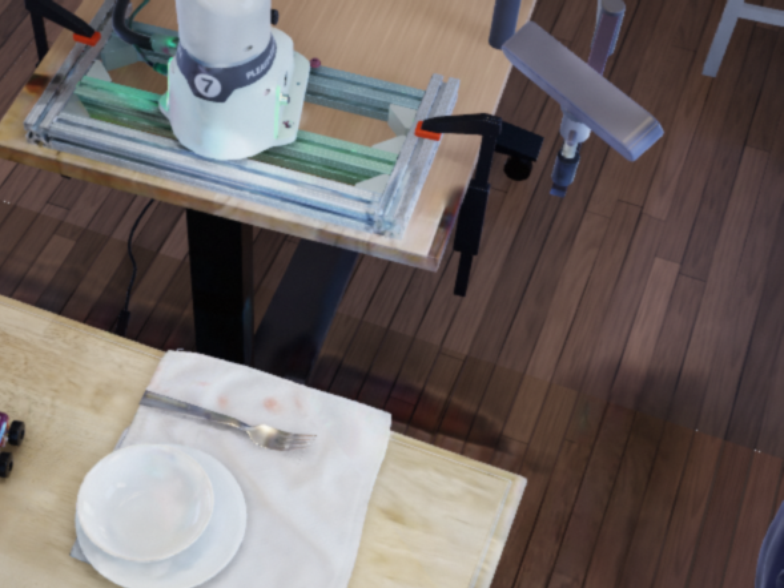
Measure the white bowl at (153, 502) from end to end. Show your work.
Physical span ≈ 13.6 cm
Edges: (77, 503), (213, 503)
Apparent span = 213 − 77 = 136 px
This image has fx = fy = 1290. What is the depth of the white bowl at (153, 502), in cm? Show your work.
Distance from the camera = focal length × physical span / apparent span = 1290 × 13.6 / 136 = 129.0 cm
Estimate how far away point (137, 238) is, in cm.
276.5
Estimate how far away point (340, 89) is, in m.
1.725
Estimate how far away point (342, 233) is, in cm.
162.9
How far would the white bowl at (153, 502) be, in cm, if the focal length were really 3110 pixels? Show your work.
Distance from the camera = focal length × physical span / apparent span = 3110 × 13.6 / 136 = 311.0 cm
